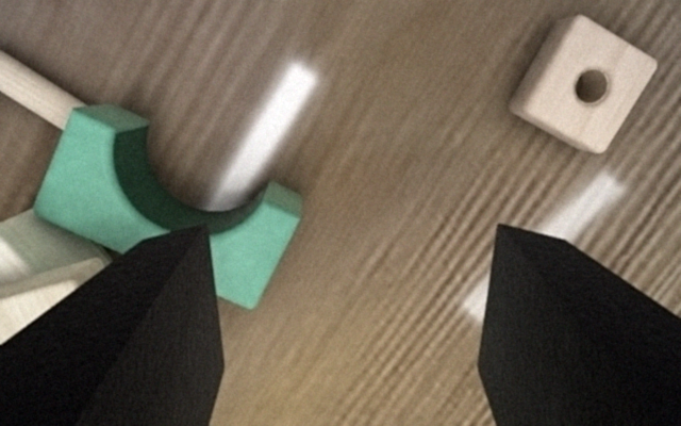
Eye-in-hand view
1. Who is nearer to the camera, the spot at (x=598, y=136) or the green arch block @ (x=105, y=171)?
green arch block @ (x=105, y=171)
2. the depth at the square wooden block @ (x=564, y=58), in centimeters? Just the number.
13.4
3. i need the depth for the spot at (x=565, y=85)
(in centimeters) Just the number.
13.6
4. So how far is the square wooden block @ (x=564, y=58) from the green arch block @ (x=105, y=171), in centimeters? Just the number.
12.1
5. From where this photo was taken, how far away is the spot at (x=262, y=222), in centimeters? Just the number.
12.4
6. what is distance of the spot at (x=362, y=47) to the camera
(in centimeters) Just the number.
14.4
